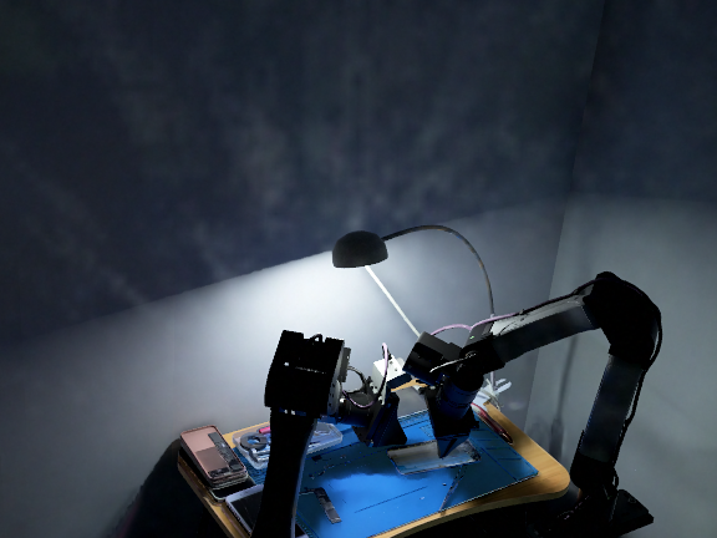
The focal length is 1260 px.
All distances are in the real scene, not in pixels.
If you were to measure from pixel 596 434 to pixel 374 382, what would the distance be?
1.276 ft

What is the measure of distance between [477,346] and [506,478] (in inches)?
12.52

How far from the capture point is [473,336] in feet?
6.55

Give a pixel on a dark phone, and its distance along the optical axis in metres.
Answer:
[218, 496], 2.057 metres

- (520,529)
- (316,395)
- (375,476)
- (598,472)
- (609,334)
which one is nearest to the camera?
(316,395)

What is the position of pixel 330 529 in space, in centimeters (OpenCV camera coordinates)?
(-4.5, 41.7, 202.0)

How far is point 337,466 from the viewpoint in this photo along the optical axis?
2.16 m

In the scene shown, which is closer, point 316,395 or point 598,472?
point 316,395

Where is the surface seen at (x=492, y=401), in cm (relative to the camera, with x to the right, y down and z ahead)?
(25.2, 25.0, 237.7)

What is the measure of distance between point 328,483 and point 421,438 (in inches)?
8.53

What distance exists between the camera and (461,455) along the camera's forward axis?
221.7 cm

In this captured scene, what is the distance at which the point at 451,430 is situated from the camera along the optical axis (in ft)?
6.89

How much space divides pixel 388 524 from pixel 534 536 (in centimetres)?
24.0

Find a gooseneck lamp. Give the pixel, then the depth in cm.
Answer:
[354,245], 197.2 cm

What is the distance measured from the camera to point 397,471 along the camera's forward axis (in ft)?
7.10

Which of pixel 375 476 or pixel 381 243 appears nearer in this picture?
pixel 381 243

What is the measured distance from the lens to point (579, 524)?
206.8 centimetres

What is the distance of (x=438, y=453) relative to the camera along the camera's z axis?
2174 millimetres

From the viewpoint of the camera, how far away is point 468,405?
2071 millimetres
